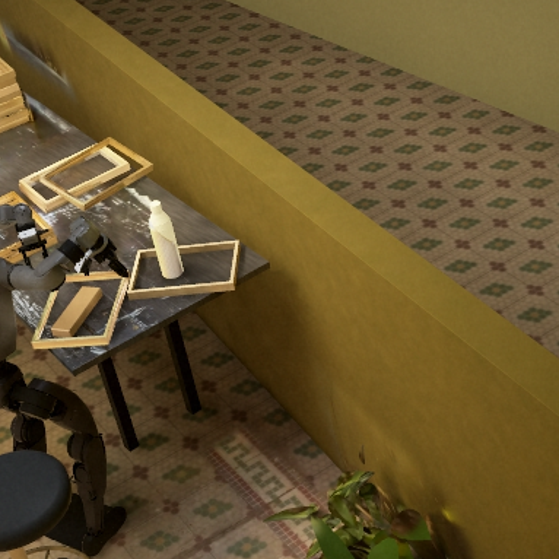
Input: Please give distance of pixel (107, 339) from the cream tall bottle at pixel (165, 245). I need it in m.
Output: 0.33 m
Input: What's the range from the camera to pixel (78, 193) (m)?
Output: 3.86 m
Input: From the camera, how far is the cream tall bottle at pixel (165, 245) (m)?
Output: 3.37 m
